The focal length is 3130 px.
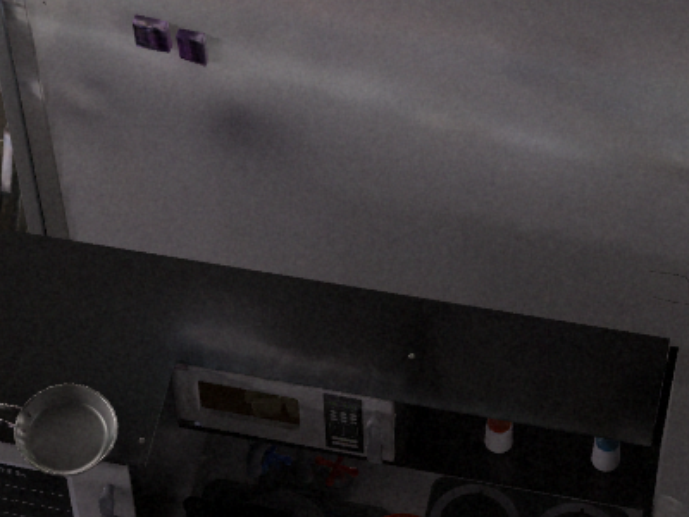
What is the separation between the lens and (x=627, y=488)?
12.671 feet

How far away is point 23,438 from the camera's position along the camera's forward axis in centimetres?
371.7

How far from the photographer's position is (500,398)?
3750 mm

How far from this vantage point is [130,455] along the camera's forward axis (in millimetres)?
3717

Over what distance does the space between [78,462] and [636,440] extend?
2.164 feet

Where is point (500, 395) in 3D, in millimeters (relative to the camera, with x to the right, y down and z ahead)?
(186, 163, 3753)

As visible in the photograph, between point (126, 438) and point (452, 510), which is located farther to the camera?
point (452, 510)

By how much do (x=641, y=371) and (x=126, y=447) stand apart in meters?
0.622

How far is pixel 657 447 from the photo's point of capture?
12.191ft

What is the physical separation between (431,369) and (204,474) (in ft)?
1.562

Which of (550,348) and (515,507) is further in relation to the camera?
(515,507)

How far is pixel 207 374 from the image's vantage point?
3805 mm

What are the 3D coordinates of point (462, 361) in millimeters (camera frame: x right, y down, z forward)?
(142, 123, 3779)

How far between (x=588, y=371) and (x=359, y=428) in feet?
0.952

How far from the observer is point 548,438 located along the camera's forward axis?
3.903 metres

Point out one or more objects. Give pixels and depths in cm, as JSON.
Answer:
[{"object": "silver frying pan", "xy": [47, 428], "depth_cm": 373.5}]

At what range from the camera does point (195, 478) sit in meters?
4.118
